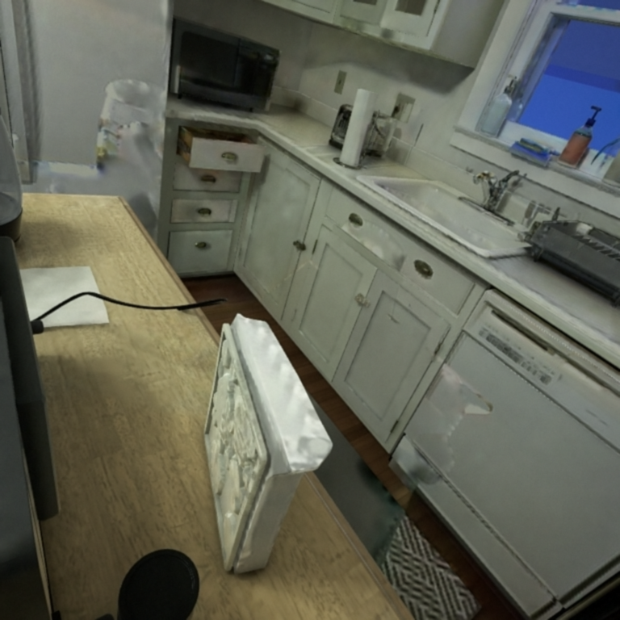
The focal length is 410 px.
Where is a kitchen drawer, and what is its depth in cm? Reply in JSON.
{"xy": [194, 254], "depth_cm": 219.5}
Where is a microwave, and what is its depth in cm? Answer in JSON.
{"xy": [224, 70], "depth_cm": 191.6}
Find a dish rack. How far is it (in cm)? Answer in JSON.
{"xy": [576, 257], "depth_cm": 121.0}
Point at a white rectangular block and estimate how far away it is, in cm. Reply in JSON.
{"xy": [225, 455], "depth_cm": 36.3}
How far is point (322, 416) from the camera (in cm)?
174.2
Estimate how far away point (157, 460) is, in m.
0.420
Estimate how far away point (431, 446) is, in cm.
138.4
